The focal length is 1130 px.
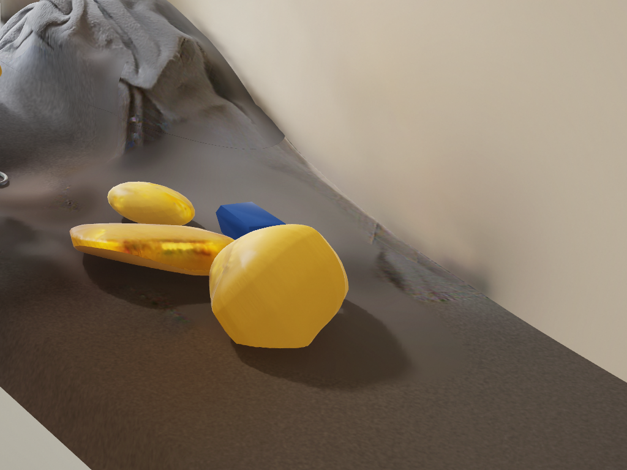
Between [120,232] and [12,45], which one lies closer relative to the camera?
[120,232]

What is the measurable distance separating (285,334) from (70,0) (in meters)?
1.14

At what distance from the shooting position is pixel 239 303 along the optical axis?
1869 millimetres

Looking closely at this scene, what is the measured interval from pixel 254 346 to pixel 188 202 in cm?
45.5

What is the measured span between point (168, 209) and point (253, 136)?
353 millimetres

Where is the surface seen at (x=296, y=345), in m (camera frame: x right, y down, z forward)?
(-0.029, 0.181, 1.855)

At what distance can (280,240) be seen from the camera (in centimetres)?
193.1

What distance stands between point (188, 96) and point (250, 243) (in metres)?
0.62

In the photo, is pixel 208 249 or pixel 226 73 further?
pixel 226 73

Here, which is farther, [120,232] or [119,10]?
[119,10]

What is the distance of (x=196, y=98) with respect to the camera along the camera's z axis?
8.063ft

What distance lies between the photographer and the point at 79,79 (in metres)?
2.52

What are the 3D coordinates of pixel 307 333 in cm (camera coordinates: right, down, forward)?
(-1.0, 16.1, 186.4)

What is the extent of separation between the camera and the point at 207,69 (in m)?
2.51

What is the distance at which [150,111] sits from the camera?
2444 mm

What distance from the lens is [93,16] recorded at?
2.56 metres

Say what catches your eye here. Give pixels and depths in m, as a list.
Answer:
- grey blanket (111, 40): 2.527 m

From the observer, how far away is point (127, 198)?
2.16 metres
